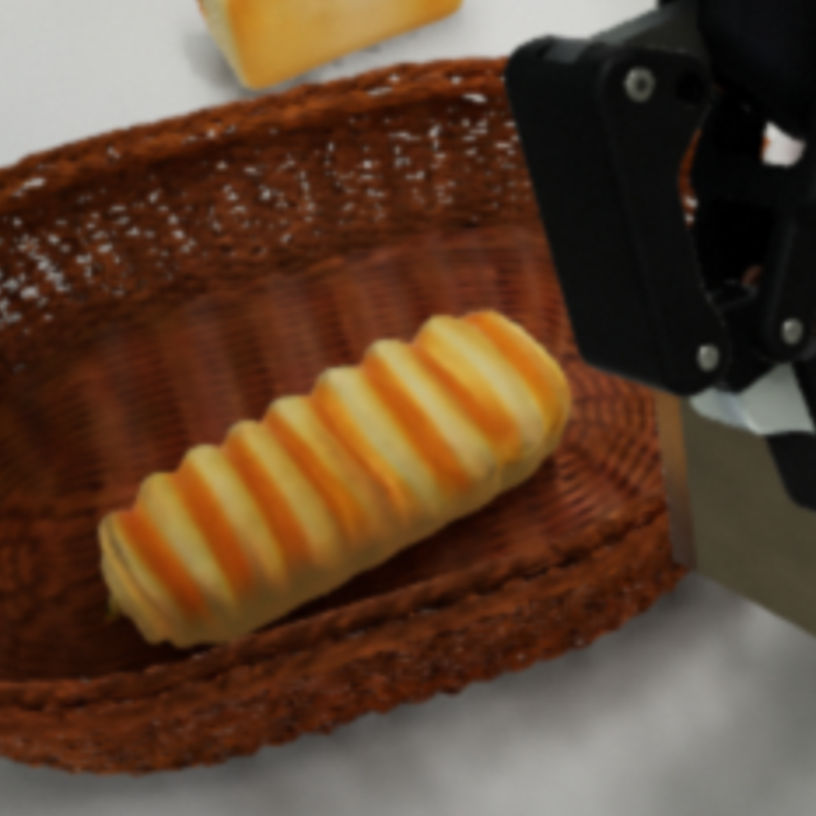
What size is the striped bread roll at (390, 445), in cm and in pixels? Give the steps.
Real size ≈ 15.5 cm
Edges: (105, 606), (549, 356)
Size in pixels = sqrt((549 - 105)^2 + (606 - 356)^2) = 510 px
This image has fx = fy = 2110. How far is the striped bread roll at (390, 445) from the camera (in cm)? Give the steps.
Depth = focal length * real size / size in pixels = 2110 * 15.5 / 510 = 64.1 cm
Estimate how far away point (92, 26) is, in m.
0.890
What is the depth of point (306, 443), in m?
0.653
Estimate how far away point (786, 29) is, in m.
0.348
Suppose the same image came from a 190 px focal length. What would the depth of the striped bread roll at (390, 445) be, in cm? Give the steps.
Depth = focal length * real size / size in pixels = 190 * 15.5 / 510 = 5.8 cm
